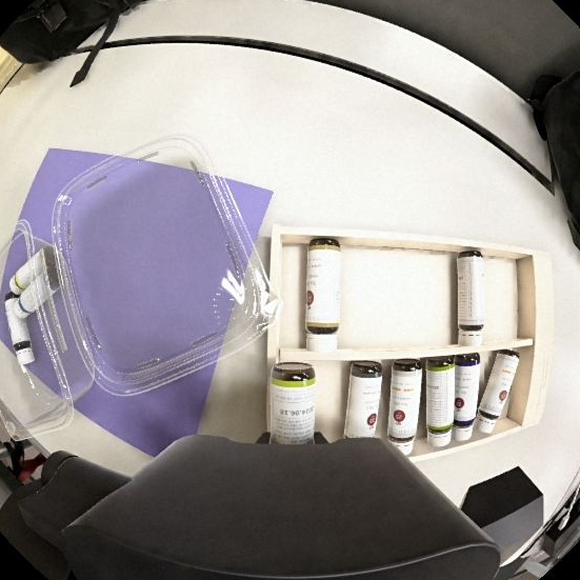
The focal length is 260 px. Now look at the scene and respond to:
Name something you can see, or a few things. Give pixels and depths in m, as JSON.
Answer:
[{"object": "clear plastic container", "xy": [180, 238], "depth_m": 0.166}, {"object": "white bottle", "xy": [288, 391], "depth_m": 0.123}, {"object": "black backpack", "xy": [78, 79], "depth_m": 0.213}]

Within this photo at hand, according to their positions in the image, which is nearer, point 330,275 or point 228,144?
point 330,275

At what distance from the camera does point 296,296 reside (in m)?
0.200

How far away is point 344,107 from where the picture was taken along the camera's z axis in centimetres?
21.3

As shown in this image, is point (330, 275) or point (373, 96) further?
point (373, 96)

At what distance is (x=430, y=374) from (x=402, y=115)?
24.8 cm

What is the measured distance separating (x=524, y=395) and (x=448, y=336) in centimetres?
11.8

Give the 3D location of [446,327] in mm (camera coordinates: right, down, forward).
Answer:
(135, 33, 199)

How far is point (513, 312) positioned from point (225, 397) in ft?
0.932

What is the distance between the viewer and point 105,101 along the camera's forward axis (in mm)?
215

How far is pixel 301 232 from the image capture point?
0.586ft

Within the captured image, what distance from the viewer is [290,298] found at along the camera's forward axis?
200 millimetres

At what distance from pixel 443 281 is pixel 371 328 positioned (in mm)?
79

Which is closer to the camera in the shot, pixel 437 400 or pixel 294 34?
pixel 437 400

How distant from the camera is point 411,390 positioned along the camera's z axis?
0.171m

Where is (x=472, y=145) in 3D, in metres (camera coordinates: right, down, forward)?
(0.201, -0.158, 0.212)

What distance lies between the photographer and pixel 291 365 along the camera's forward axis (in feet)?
0.457

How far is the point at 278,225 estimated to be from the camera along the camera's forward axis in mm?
178
